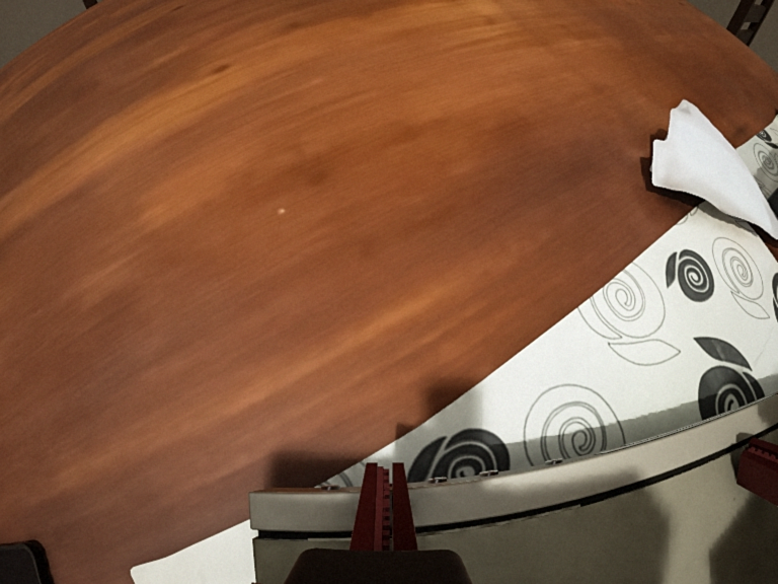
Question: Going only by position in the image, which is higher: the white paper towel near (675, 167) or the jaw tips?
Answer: The white paper towel near (675, 167) is higher in the image.

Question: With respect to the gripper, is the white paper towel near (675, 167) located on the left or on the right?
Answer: Should be right.

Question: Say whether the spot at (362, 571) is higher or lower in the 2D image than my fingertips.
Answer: The spot at (362, 571) is lower in the 2D image.

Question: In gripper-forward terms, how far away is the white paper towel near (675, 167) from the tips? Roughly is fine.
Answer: 13 centimeters.

